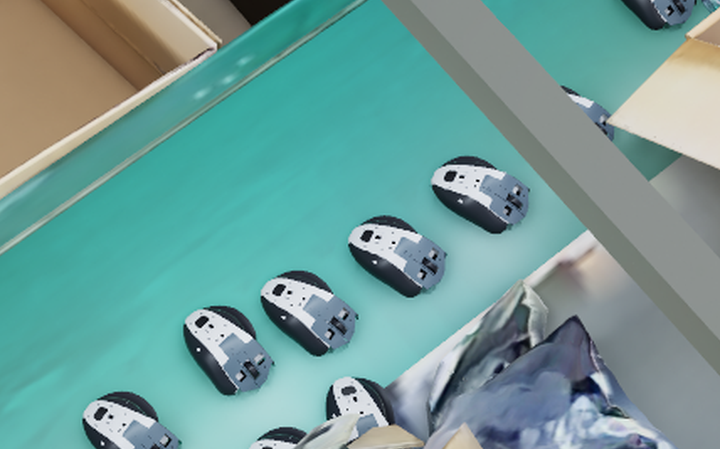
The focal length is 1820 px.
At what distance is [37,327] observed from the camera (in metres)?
2.095

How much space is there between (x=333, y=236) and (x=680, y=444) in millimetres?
460

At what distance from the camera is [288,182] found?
2191 millimetres

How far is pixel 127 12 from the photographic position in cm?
235.0

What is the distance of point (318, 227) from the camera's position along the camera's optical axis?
2.173 metres

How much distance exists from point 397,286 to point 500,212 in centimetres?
15.4

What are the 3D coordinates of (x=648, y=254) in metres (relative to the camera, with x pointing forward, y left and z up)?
(0.934, -0.145, -0.015)

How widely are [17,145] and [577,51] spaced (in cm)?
77.2

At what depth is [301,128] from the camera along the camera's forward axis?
2.218 metres

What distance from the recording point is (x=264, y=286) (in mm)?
2136

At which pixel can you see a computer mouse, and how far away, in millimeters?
[301, 306], 2096 millimeters

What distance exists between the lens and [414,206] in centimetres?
219.5

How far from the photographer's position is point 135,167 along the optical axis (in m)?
2.178

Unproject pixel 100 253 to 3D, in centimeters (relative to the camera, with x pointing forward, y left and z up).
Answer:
(213.5, 30.6, -3.4)

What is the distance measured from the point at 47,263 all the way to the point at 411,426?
46.2 centimetres
